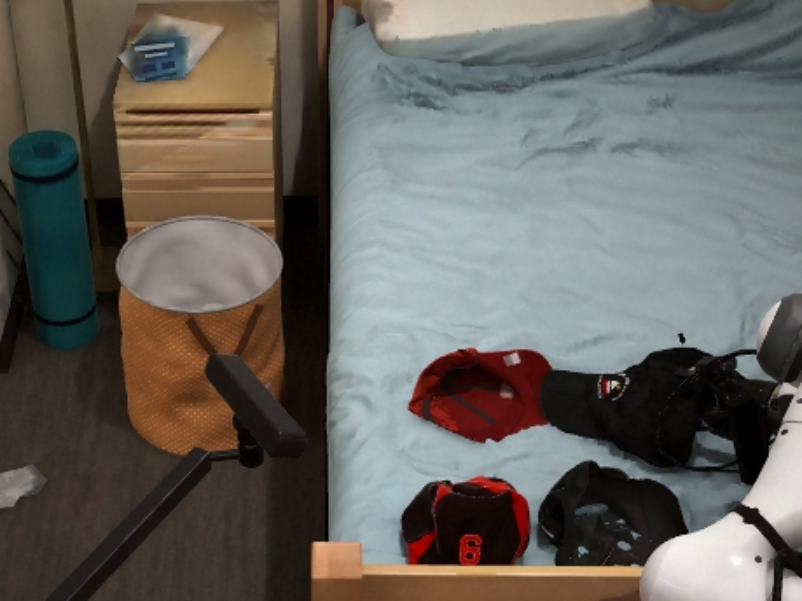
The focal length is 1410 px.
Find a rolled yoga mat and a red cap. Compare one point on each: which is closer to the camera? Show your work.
Rolled yoga mat: at (65, 250), depth: about 354.4 cm
Red cap: at (448, 395), depth: about 232.2 cm
Depths: 232.2 < 354.4
Closer to the camera: red cap
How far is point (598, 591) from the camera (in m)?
1.810
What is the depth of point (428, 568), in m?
1.811
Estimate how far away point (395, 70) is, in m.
3.148
